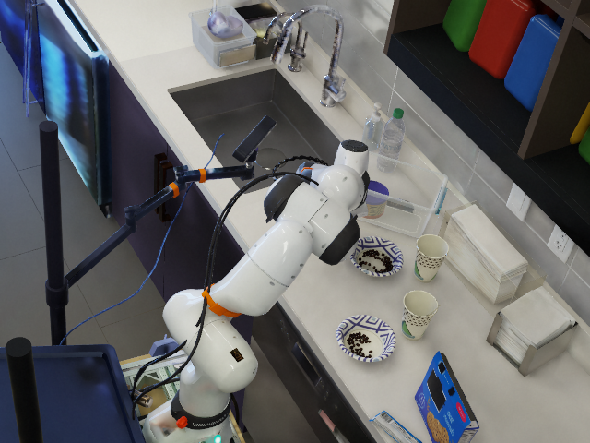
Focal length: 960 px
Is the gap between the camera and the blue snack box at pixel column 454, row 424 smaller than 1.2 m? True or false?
false
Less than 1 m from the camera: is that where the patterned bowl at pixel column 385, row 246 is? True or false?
false
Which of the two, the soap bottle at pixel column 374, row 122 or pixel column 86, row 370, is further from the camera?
the soap bottle at pixel column 374, row 122
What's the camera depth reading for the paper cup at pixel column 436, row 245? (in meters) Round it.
2.6 m
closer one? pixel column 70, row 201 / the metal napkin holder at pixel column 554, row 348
the metal napkin holder at pixel column 554, row 348
